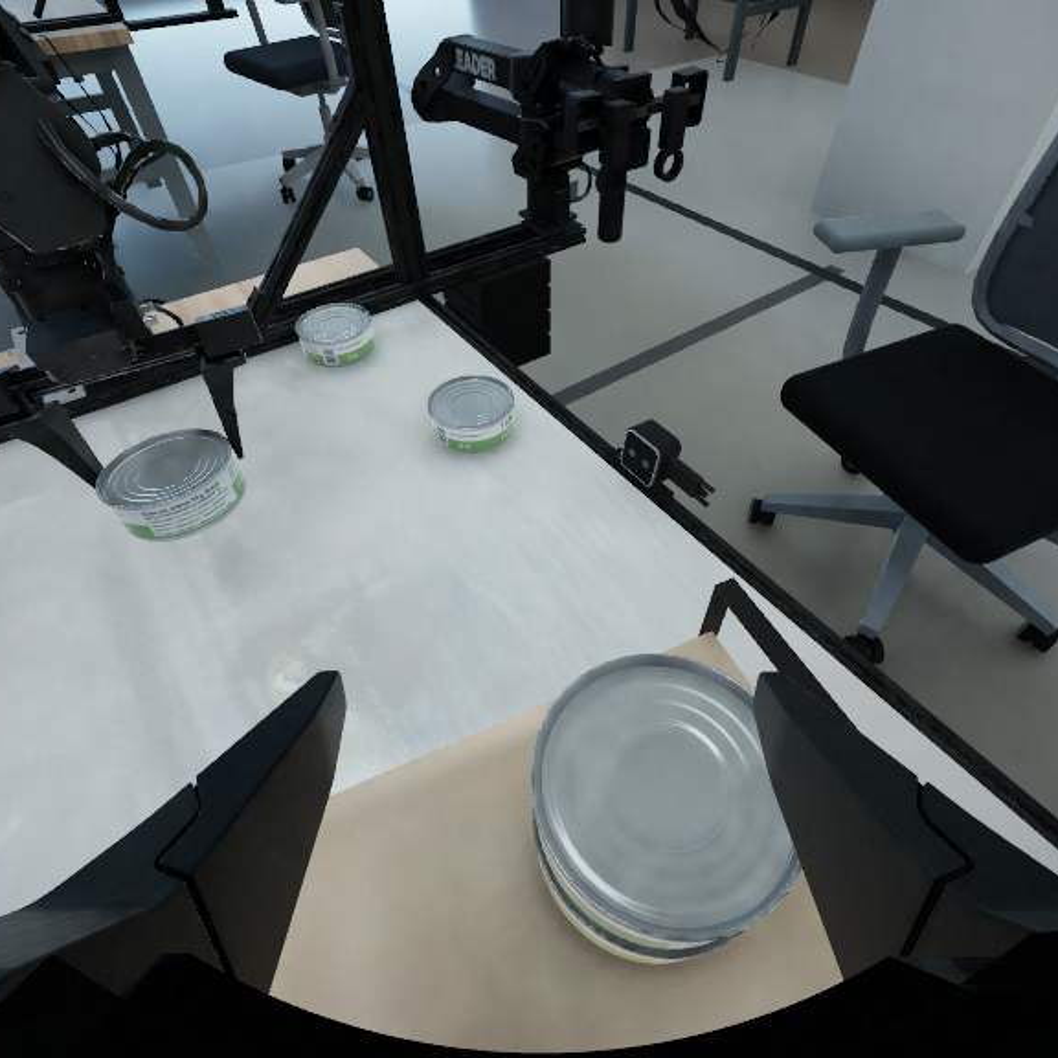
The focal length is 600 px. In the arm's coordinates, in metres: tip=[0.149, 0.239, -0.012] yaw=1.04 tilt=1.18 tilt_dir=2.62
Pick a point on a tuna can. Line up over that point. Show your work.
Tuna can: pixel (140, 480)
Going straight down, the gripper lands at: (551, 807)
Error right in the picture ≈ -0.273 m
Error up in the picture ≈ 0.233 m
Picture right, in the arm's axes = (cos(yaw), sin(yaw)) = (cos(1.04), sin(1.04)) = (0.506, 0.862)
Picture up, in the arm's axes = (-sin(yaw), cos(yaw)) = (-0.862, 0.506)
Move = error right * picture right + error up * picture up = -0.273 * (0.506, 0.862) + 0.233 * (-0.862, 0.506) = (-0.339, -0.117) m
Target = tip + move = (0.149, 0.239) + (-0.339, -0.117) = (-0.190, 0.122) m
Length of the move = sqrt((-0.339)^2 + (-0.117)^2) = 0.359 m
Lined up to begin with (within 0.02 m)? 0.359 >= 0.02, so no
